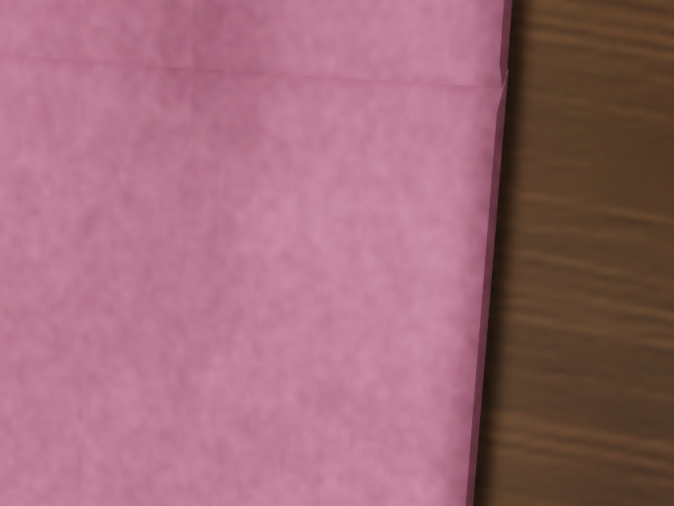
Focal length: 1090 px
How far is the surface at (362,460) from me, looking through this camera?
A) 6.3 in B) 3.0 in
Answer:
A) 6.3 in
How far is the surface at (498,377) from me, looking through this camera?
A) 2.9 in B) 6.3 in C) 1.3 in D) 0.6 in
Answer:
B) 6.3 in
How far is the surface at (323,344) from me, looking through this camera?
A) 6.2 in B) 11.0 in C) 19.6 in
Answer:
A) 6.2 in
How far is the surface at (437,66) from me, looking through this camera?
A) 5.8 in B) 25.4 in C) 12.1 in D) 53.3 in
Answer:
A) 5.8 in
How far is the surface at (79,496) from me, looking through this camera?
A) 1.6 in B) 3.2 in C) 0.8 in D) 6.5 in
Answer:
D) 6.5 in
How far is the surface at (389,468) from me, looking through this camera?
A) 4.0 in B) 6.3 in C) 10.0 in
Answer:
B) 6.3 in
